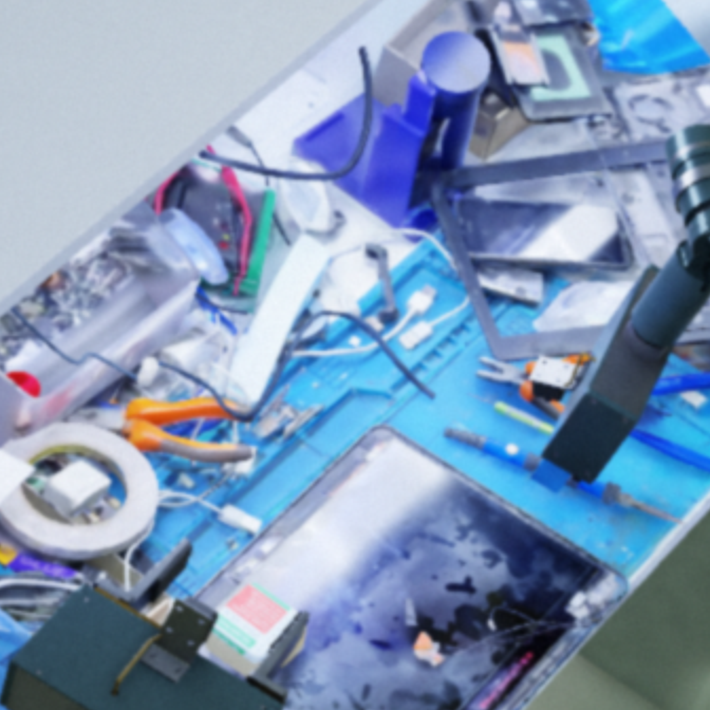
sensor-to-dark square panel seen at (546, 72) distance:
2.9 m
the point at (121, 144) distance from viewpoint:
2.2 m
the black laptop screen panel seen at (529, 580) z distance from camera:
2.6 m
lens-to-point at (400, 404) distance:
2.7 m
